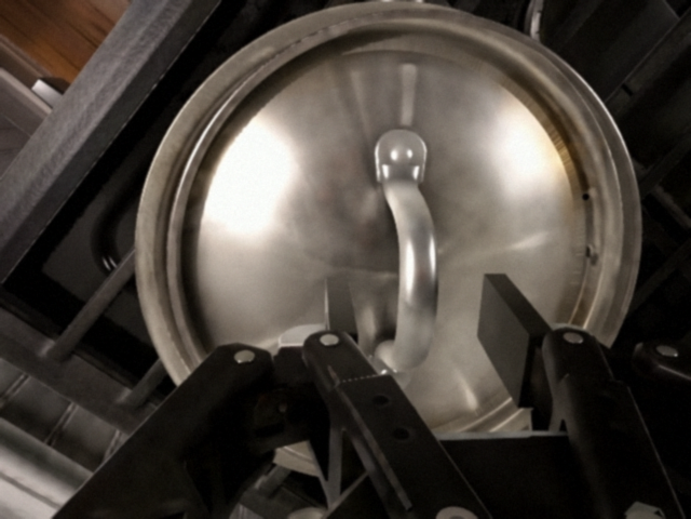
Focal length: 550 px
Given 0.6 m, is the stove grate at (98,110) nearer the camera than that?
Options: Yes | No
Yes
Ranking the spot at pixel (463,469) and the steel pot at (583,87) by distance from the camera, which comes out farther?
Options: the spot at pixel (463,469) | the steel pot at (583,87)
the steel pot at (583,87)
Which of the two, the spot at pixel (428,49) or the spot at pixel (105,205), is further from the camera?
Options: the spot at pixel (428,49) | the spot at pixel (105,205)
the spot at pixel (105,205)
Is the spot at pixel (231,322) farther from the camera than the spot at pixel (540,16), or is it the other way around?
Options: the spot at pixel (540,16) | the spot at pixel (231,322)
the spot at pixel (540,16)
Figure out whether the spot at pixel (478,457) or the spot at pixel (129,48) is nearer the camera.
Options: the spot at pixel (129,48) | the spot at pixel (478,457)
the spot at pixel (478,457)
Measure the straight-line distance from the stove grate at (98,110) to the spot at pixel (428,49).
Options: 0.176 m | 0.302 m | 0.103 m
0.176 m
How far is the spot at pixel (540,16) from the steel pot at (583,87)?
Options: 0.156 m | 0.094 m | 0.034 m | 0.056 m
0.156 m
